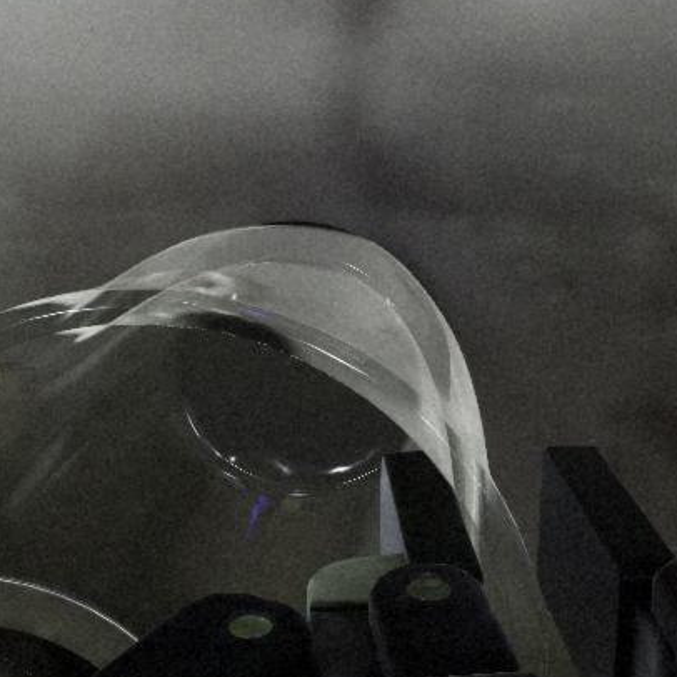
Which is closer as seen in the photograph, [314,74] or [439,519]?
[439,519]

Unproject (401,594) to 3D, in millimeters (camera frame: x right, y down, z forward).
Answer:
(6, 25, 120)

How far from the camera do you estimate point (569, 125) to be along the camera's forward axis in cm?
23.3

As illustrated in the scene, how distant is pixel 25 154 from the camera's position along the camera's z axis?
246 millimetres

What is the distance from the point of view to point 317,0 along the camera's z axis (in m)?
0.231

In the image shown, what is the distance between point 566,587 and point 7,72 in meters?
0.154

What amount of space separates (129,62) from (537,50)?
79mm

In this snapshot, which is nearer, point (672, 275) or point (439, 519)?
point (439, 519)

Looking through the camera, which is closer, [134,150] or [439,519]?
[439,519]

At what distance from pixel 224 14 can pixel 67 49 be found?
0.107 ft

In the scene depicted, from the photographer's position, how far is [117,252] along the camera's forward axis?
0.250m

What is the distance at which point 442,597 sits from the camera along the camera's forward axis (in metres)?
0.120

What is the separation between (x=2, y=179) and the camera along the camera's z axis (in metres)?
0.248

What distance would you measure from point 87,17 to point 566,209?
0.101 m

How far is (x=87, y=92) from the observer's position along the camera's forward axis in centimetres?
24.1

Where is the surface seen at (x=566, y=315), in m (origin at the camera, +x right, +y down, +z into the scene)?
(0.045, -0.004, 0.244)

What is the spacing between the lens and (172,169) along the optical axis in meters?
0.244

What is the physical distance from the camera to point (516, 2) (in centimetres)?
22.8

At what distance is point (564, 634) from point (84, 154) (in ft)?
0.463

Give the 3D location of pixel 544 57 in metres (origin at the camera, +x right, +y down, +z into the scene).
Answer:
(0.039, -0.053, 0.230)

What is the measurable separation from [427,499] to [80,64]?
0.132m
